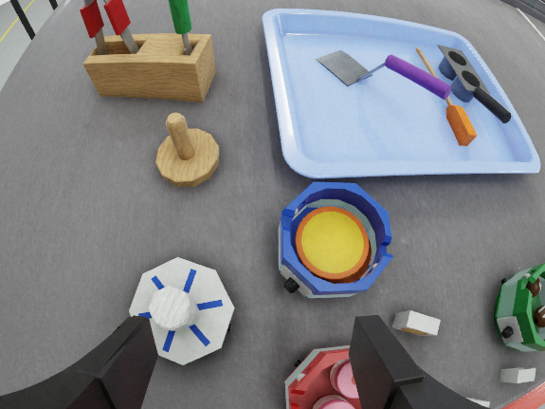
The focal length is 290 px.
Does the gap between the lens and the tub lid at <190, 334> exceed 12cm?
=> yes
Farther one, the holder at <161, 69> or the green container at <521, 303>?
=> That's the holder.
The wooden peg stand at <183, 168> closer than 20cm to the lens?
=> no
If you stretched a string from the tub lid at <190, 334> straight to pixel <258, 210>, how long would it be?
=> My estimate is 11.7cm.
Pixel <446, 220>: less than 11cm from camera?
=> no
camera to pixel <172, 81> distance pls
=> It's about 27.2cm away.
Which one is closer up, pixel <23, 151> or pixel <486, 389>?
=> Pixel <486, 389> is closer to the camera.
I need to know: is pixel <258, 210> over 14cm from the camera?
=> yes
